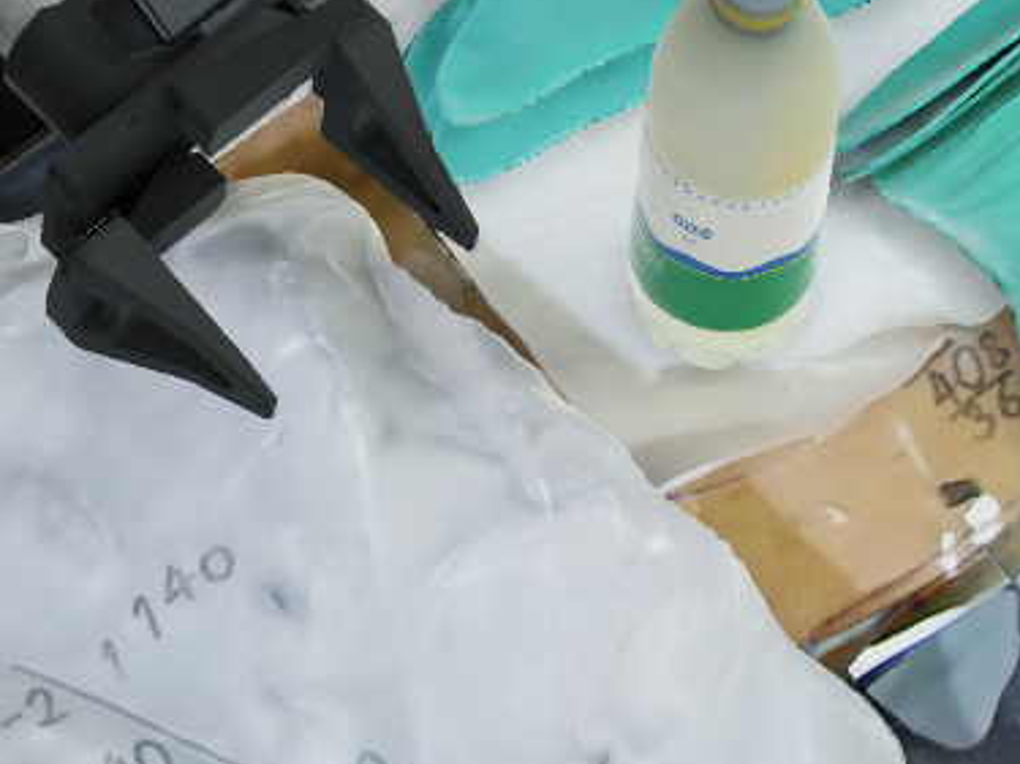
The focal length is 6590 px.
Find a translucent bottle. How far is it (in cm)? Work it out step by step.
Pixel: (743, 216)
Opposite edges: (636, 164), (829, 189)
Size in pixels = √((829 − 636)² + (189 − 164)²) = 195 px
Real size ≈ 6.4 cm
Distance from the camera = focal length × real size / size in pixels = 6590 × 6.4 / 195 = 216.3 cm
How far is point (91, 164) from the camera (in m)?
2.109
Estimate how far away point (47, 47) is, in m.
2.127
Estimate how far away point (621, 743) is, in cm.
219.2
